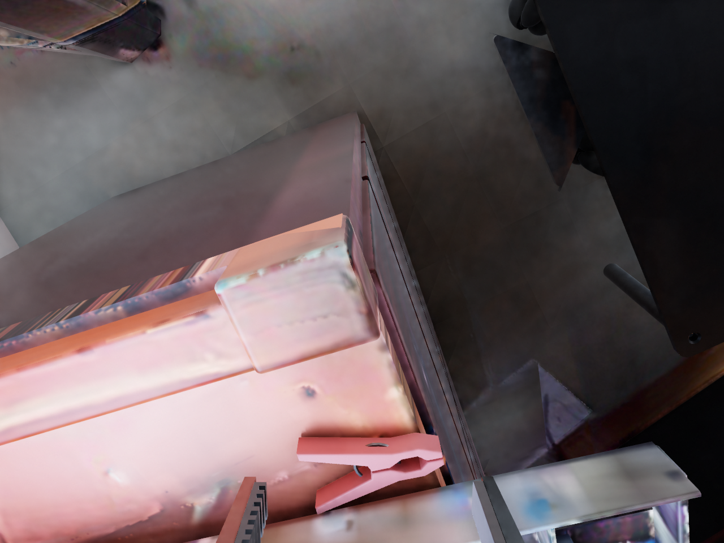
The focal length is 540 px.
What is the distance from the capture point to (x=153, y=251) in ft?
1.037

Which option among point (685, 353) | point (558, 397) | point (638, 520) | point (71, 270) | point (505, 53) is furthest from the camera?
point (558, 397)

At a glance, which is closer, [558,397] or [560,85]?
[560,85]

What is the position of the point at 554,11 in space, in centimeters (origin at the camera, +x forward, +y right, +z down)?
(42.0, 14.9, -20.2)

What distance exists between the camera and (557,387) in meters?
0.932

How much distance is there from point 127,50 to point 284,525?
26.78 inches

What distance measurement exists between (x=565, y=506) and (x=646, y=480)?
32 millimetres

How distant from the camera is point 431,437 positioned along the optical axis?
0.674ft

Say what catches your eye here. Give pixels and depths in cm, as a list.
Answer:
- pink clothes peg [421, 453]: 19.8 cm

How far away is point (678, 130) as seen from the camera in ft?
1.489

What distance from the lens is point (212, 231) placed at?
1.023 ft

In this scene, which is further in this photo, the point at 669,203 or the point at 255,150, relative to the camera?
the point at 255,150

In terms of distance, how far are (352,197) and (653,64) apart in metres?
0.311

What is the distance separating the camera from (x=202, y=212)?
15.16 inches

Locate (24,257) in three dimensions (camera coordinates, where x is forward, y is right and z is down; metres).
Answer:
(0.495, -0.309, -0.013)

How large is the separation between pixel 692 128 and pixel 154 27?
634 mm

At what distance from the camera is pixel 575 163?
712mm

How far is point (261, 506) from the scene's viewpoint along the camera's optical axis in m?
0.161
